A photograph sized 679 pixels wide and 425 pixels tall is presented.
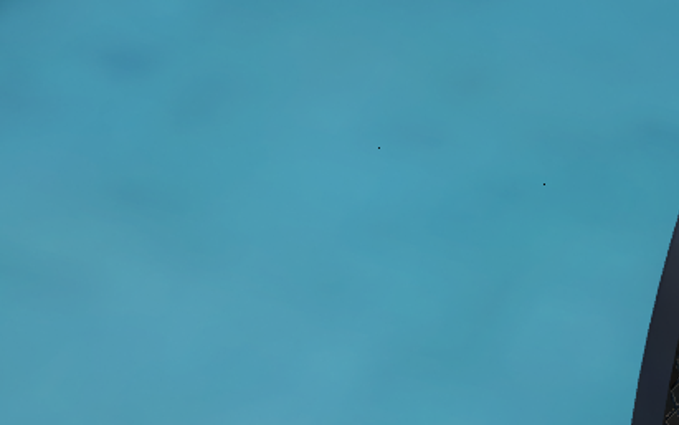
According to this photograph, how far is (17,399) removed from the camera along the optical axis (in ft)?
1.76

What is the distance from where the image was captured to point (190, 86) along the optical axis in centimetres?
57.5

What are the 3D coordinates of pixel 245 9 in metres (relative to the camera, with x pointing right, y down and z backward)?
(-0.010, -0.022, -0.586)

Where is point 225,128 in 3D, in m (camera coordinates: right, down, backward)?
(-0.012, -0.009, -0.570)

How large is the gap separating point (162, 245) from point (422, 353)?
1.26 inches

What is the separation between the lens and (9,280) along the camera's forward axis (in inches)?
21.71

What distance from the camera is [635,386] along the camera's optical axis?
537mm

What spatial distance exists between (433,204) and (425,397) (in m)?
0.03

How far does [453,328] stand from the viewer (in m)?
0.54

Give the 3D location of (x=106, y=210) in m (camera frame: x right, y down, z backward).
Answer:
(-0.024, 0.000, -0.560)

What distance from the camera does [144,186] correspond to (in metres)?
0.56

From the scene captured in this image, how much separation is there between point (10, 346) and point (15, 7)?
0.06 meters

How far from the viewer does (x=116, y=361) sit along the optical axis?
0.54 m

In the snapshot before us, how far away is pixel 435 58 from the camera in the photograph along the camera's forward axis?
0.58 metres

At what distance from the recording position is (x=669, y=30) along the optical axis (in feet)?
1.91
